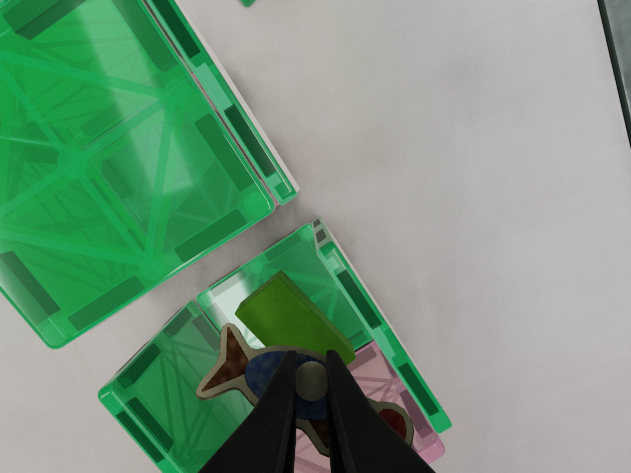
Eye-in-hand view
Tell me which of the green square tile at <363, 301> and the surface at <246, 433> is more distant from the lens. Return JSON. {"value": "green square tile at <363, 301>"}
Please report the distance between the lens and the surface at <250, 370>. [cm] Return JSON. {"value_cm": 10.9}
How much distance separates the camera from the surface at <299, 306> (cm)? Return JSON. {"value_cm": 15.7}
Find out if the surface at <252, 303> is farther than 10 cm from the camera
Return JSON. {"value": true}
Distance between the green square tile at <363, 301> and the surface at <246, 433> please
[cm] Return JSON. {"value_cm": 4.7}
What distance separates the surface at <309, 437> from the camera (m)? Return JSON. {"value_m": 0.101}
